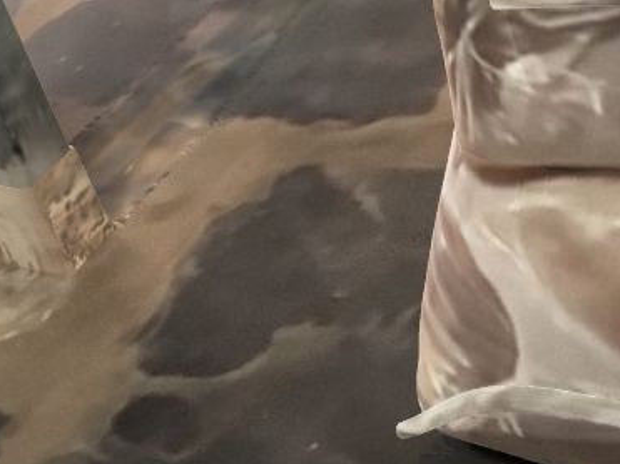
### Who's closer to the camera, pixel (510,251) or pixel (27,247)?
pixel (510,251)

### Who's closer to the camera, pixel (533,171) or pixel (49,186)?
pixel (533,171)

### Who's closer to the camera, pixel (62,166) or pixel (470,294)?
pixel (470,294)

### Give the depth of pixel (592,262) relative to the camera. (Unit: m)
0.708 m

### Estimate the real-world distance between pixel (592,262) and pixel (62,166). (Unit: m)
0.596 m

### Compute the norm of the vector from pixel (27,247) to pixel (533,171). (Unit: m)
0.603 m

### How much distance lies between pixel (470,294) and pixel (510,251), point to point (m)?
0.058 m

